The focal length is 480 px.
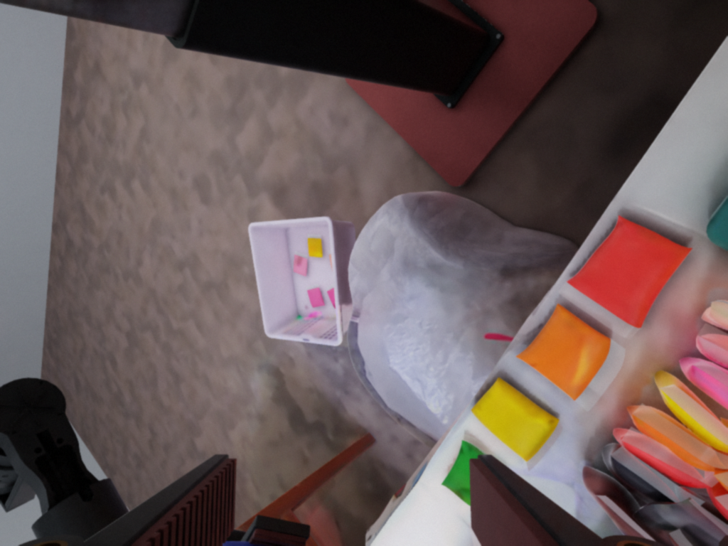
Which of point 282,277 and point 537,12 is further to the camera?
point 282,277

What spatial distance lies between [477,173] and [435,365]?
49.8 cm

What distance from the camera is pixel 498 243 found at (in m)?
0.972

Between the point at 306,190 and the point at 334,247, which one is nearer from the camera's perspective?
the point at 334,247

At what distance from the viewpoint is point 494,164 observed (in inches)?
45.45

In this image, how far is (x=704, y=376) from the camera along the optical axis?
28.3 cm

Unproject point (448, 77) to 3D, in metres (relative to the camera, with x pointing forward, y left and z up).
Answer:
(1.056, -0.188, 0.435)

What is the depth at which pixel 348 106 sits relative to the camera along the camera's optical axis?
1367mm

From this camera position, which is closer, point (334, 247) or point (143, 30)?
point (143, 30)

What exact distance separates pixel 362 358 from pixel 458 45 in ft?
2.315

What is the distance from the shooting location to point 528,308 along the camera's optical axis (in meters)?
0.911

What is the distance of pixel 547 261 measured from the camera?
0.935m

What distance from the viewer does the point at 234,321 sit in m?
1.905

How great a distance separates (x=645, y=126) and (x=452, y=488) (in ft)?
2.804

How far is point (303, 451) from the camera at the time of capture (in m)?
1.821

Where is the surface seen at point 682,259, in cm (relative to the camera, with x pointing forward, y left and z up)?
(31.3, -21.0, 0.9)

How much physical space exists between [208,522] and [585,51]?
1132 millimetres

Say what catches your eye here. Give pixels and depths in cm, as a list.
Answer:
- yellow bag (496, 411): 41.1 cm
- red bag (625, 277): 33.0 cm
- orange bag (575, 351): 36.0 cm
